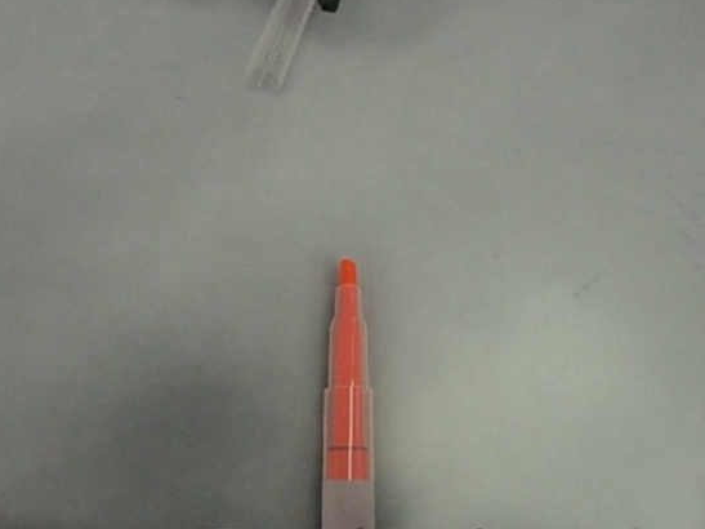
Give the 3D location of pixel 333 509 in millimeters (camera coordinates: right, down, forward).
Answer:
(-4, 45, 117)

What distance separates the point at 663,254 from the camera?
0.145 metres

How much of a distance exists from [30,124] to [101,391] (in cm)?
7.3

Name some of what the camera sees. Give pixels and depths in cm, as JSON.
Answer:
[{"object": "clear pen cap", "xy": [284, 43], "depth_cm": 15.5}]

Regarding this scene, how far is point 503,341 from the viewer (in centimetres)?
13.7

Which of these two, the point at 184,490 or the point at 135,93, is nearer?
the point at 184,490

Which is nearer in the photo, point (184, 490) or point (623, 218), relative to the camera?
point (184, 490)

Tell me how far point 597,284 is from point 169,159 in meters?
0.107

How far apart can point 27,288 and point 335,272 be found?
2.77 inches

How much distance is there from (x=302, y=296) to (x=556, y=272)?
0.193 ft

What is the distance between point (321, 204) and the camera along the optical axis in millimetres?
148

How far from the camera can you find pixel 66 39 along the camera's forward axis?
165mm

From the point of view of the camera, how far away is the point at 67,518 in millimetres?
124

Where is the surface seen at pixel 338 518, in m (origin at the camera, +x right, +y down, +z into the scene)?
(-0.003, 0.046, 0.116)

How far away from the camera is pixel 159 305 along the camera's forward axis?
0.139 m

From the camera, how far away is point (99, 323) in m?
0.137

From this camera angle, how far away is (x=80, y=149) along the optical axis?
153 mm
